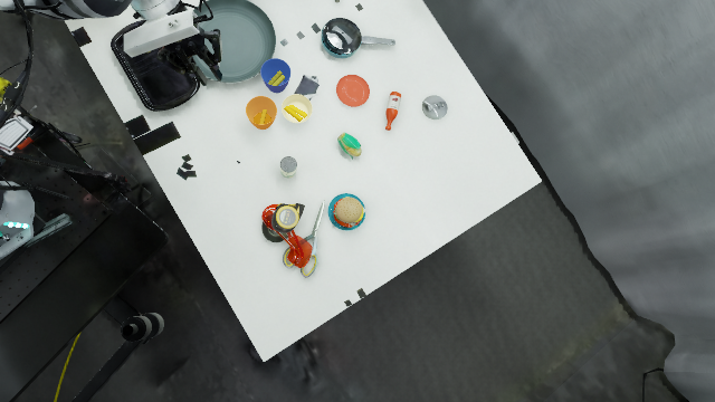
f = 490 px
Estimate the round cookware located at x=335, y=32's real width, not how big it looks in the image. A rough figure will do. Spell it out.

Eleven centimetres

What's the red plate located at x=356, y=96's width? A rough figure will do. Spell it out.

Nine centimetres

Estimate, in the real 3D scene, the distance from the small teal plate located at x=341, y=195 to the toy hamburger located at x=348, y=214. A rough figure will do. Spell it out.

Nine centimetres

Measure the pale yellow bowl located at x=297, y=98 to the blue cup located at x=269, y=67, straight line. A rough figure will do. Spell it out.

Eleven centimetres

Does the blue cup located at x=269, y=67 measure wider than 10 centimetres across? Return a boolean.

False

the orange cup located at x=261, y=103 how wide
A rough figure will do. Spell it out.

Eight centimetres

